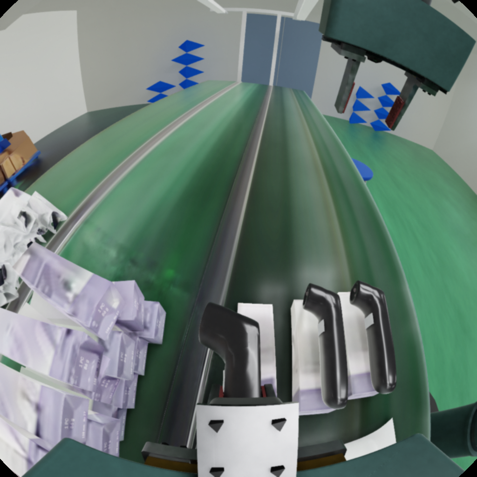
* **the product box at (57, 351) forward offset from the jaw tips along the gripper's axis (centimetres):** 0.7
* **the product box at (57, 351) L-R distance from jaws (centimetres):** 15.9 to the left
